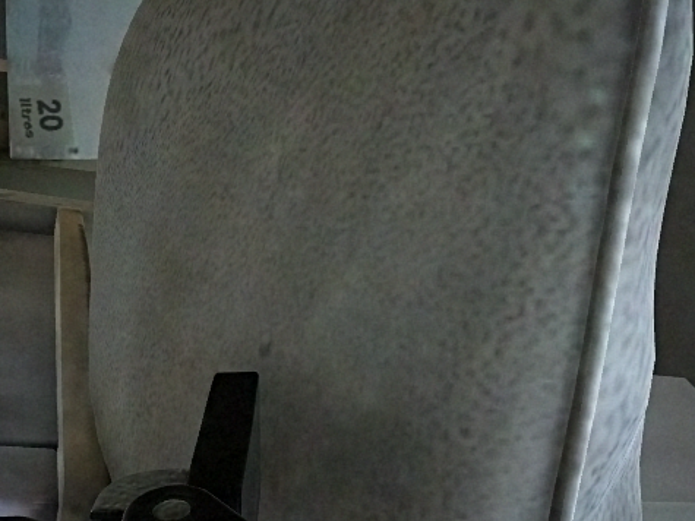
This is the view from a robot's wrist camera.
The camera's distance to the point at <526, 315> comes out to 14 centimetres.
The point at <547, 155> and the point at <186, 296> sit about 9 centimetres from each other.
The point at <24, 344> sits 29 centimetres from the camera.
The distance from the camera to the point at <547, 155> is 14 centimetres.
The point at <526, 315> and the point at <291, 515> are 5 centimetres apart.
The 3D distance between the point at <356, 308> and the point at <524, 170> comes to 4 centimetres.
